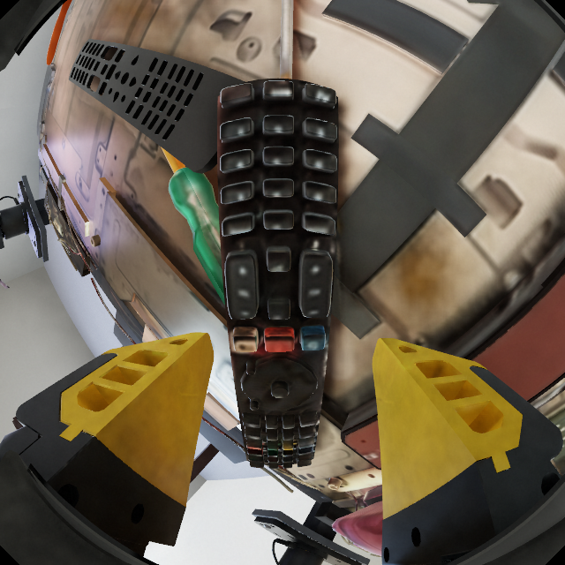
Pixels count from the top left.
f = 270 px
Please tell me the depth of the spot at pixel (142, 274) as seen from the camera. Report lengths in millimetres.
about 187 mm
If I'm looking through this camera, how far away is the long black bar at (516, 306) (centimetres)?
about 7.4 cm
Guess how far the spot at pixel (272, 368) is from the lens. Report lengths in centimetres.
about 12.6 cm
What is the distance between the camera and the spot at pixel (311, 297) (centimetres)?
about 10.9 cm
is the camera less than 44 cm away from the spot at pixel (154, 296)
yes
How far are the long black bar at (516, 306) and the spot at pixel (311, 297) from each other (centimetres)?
about 8.5 cm
